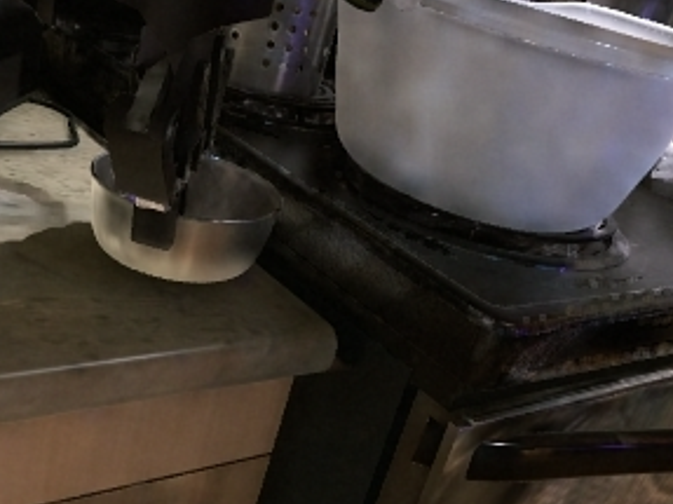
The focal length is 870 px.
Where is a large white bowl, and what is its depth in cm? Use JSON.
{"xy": [479, 78], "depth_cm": 47.3}
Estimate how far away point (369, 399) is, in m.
0.501
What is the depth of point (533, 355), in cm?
44.6
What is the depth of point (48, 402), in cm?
40.7
